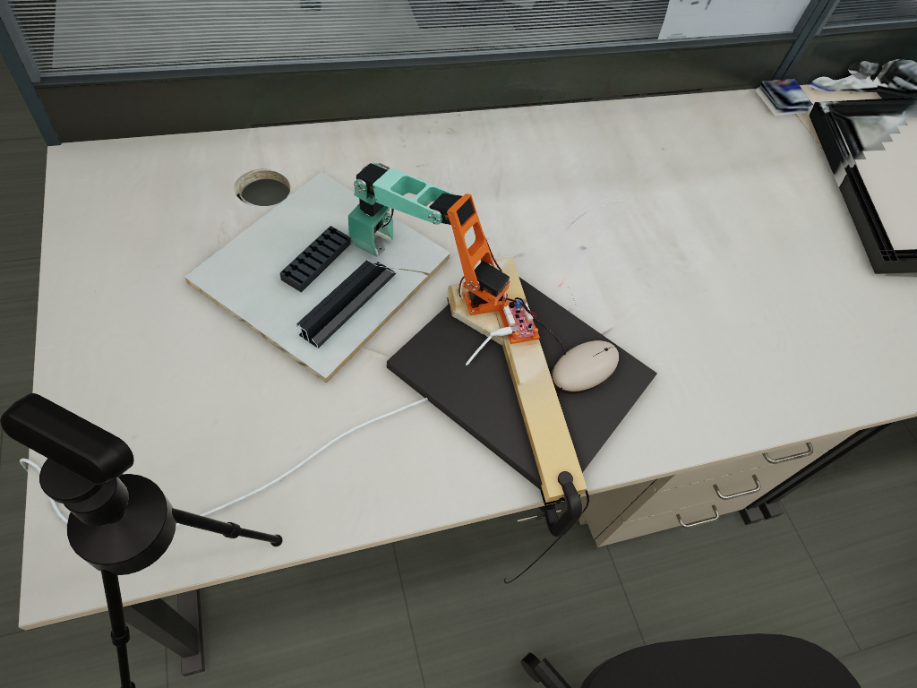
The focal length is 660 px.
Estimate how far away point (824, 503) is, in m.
1.73
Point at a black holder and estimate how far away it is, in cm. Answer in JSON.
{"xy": [332, 242], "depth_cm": 98.7}
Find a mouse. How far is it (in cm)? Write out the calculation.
Pixel: (574, 377)
Edge pixels: (574, 346), (595, 387)
Span in the image = √((595 − 574)² + (387 − 346)²) = 46 px
True span ≈ 6.5 cm
Depth = focal length × true span / span in the image = 660 × 6.5 / 46 = 93.3 cm
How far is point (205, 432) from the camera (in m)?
0.84
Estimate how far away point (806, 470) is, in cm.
144.1
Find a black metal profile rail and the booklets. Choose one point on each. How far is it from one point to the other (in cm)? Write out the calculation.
Black metal profile rail: pixel (370, 276), depth ≈ 95.9 cm
Booklets: pixel (793, 99), depth ≈ 135.0 cm
Offset in the image plane ≈ 90.9 cm
Depth offset = 135.0 − 95.9 = 39.1 cm
Straight-line distance = √(offset in the image plane² + depth offset²) = √(90.9² + 39.1²) = 99.0 cm
